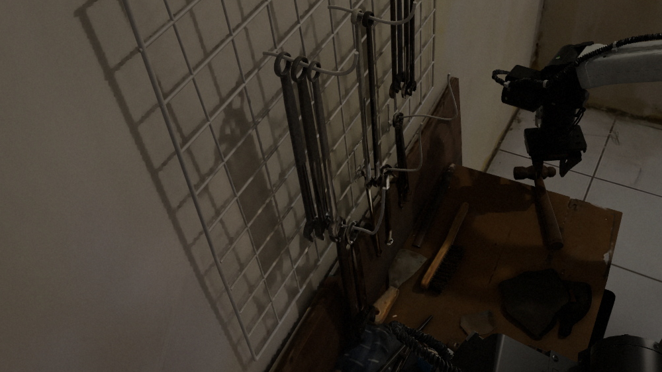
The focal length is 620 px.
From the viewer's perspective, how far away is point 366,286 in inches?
43.14

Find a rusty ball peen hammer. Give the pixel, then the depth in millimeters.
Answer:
(545,208), 1220 millimeters

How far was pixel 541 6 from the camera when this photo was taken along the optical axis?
1.93 metres

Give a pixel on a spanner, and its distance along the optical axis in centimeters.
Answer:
(310,126), 67.8 centimeters

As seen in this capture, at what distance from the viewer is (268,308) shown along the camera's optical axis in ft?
2.83

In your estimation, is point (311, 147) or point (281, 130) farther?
point (281, 130)

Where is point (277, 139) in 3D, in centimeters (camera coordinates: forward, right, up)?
(74.9, -6.4, 5.6)

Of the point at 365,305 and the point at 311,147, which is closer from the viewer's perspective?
the point at 311,147

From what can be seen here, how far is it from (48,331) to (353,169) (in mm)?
564

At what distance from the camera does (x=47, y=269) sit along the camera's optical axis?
19.31 inches

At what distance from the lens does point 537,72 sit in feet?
3.61

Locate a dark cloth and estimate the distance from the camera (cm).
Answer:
(545, 298), 108.2 cm

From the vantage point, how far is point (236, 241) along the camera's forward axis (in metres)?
0.70

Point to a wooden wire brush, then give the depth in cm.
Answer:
[437,282], 113.1 cm

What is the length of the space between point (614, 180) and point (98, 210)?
168.8 centimetres

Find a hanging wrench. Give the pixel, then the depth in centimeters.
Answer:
(404, 159), 108.0 centimeters

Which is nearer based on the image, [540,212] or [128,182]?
[128,182]

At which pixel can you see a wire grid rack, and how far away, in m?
(142,47), 0.478 m

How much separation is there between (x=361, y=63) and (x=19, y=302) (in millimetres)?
460

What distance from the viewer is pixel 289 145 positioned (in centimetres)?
77.9

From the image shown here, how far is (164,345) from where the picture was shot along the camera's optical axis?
0.67 metres

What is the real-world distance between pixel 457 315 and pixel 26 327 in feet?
2.55

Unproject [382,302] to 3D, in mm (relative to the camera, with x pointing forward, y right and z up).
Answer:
(1117, 93, -208)
